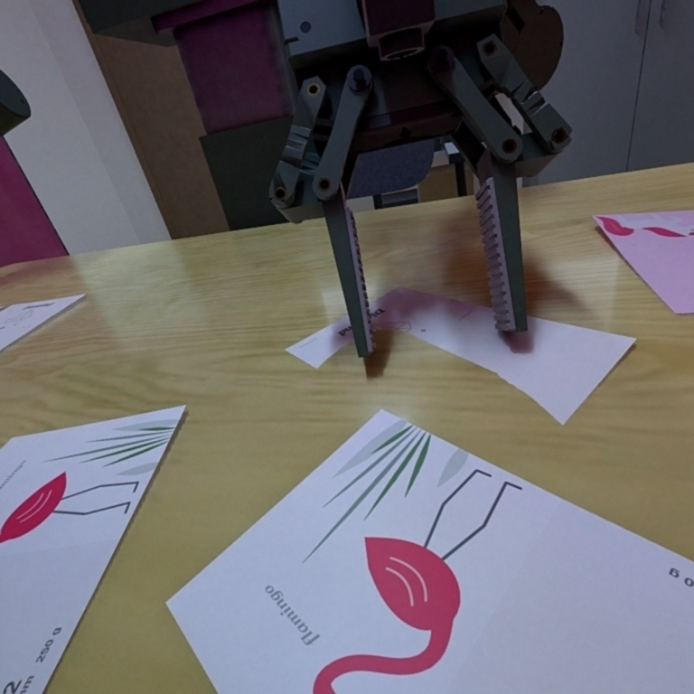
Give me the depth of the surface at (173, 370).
9.3 in

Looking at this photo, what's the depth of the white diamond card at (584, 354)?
6.8 in

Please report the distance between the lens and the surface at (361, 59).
7.0 in

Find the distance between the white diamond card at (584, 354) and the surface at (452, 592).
4.6 in

